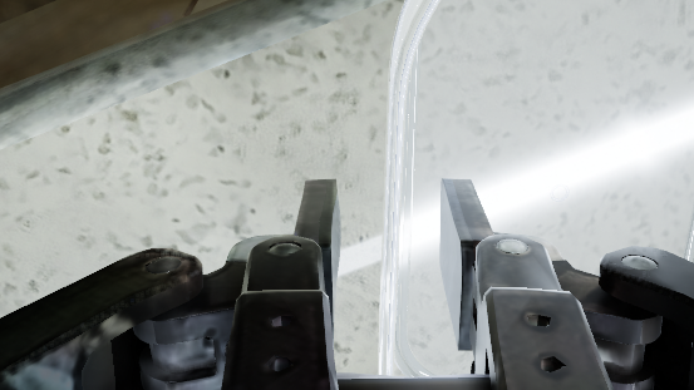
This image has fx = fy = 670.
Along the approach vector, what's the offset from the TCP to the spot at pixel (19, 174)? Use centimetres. 3.4
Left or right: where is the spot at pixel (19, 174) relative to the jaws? left
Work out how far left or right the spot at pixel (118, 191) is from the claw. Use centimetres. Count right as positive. -7.7
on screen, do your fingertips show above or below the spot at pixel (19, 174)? below
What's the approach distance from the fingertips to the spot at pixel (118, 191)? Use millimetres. 38
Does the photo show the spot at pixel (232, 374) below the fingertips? yes
